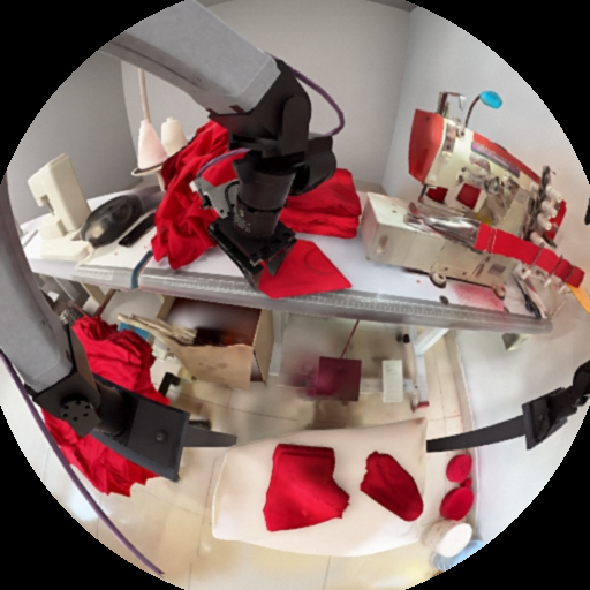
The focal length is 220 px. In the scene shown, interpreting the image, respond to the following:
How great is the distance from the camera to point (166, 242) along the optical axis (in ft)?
1.240

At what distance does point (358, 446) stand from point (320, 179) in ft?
1.819

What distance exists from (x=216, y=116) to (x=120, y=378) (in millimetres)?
636

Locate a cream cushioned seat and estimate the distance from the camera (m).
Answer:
(365, 519), 0.289 m

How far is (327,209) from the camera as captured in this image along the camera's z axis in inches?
17.21

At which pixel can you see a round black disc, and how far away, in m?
[114,219], 0.431 m

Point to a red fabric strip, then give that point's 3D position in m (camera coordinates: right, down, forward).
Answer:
(521, 248), at (0.459, -0.095, 0.259)

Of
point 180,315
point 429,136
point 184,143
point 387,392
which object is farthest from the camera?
point 387,392

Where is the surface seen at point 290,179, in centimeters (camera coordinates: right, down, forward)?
(-0.4, -11.6, 19.7)

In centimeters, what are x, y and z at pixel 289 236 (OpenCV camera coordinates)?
(-0.7, -8.2, 29.8)

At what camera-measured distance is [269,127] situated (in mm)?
137

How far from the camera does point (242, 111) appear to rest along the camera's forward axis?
118 mm

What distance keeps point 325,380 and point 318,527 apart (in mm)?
668

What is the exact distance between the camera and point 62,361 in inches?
3.68

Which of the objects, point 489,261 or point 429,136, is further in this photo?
point 489,261

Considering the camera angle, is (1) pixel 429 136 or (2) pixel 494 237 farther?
(2) pixel 494 237

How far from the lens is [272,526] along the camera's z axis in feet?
0.862

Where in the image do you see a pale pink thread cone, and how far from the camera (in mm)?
[151,149], 364 mm

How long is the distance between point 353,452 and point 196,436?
1.237ft

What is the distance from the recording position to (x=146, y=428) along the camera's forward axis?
188 mm

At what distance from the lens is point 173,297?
75.3cm
